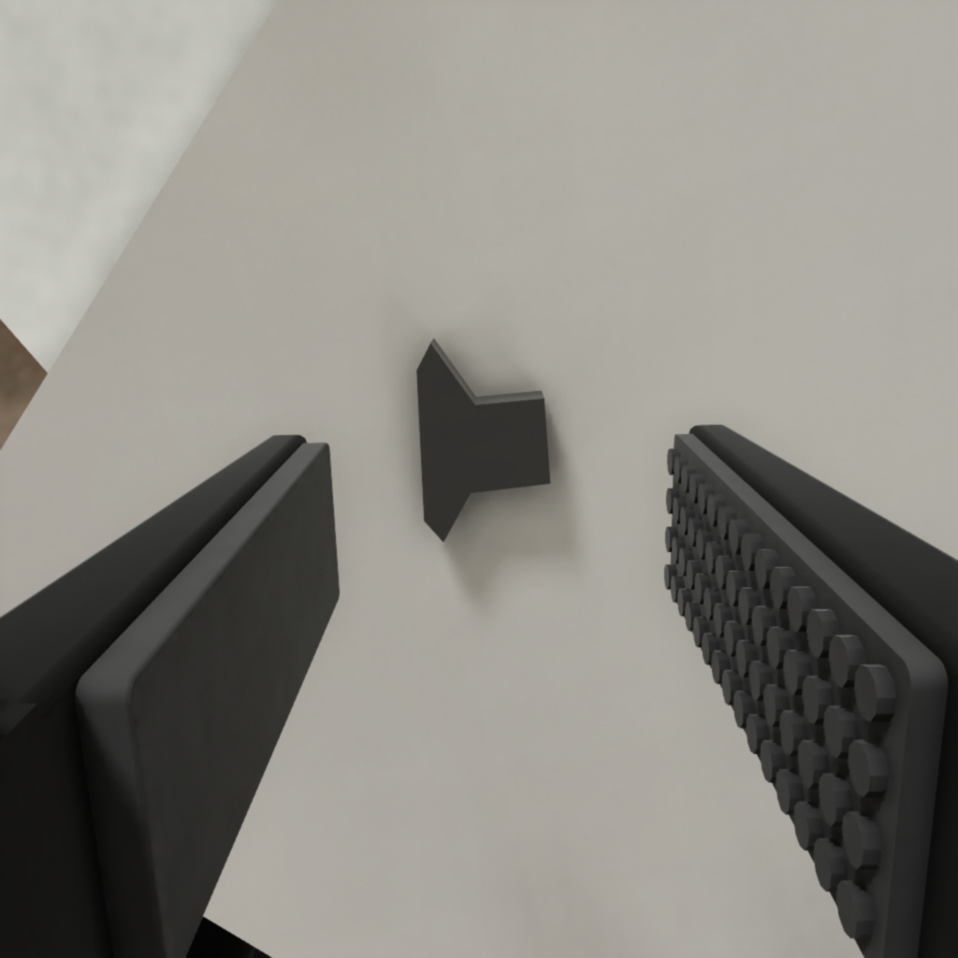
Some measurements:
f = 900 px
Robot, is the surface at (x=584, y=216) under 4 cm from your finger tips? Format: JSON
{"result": false}
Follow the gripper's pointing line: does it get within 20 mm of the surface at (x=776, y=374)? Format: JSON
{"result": false}
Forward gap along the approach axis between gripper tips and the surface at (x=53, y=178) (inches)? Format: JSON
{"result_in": 3}
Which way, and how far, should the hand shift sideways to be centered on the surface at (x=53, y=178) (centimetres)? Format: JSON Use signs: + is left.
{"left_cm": 8}
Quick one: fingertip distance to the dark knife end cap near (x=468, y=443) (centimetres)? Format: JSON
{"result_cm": 4}
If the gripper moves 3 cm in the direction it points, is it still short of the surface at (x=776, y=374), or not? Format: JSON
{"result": true}
